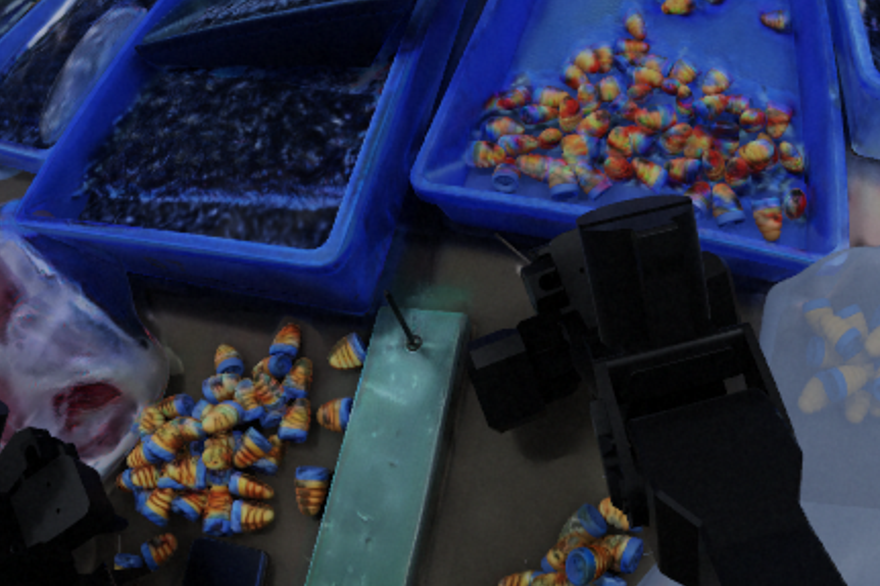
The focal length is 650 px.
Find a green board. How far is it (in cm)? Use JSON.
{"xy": [409, 344], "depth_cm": 50.8}
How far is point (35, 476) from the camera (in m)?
0.372
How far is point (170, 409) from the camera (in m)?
0.542
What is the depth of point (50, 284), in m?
0.533
